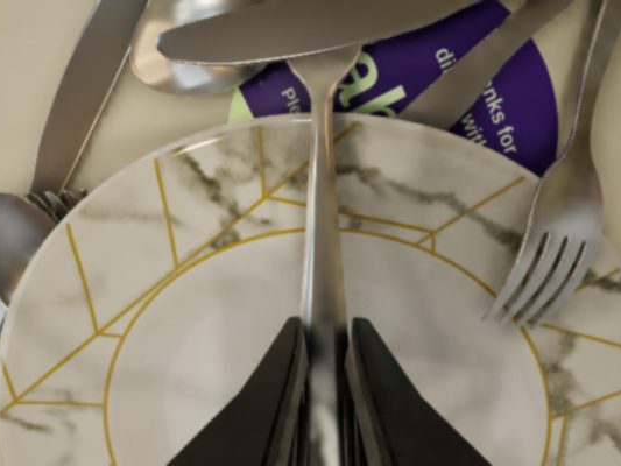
What's the distance to the silver fork near (327, 423) from the camera position? Use millimeters. Use a full sentence. Answer: Measured from the camera, the silver fork near (327, 423) is 89 mm away.
How far back from the lens is the surface at (156, 240)? Use millimeters. Tell me briefly. Answer: The surface at (156, 240) is at a depth of 134 mm.
If I'm looking through this camera, how far away is the surface at (47, 418)? Use millimeters. Use a full sentence. Answer: As far as I can tell, the surface at (47, 418) is 154 mm from the camera.
ok so the surface at (313, 30) and the surface at (199, 108), which one is further away from the camera in this shot
Use a full sentence. Answer: Of the two, the surface at (313, 30) and the surface at (199, 108), the farther is the surface at (199, 108).
How far into the scene is the silver knife near (484, 66), counting from the camera? Use millimeters. Use a full sentence. Answer: The z-distance from the camera to the silver knife near (484, 66) is 127 mm.
At what distance from the camera does the surface at (242, 69) appear? Use millimeters. Use a full sentence. Answer: The surface at (242, 69) appears at a camera distance of 120 mm.
Determine whether the surface at (577, 66) is positioned at a distance of less than 240 mm from the camera. (yes/no) Answer: Yes.
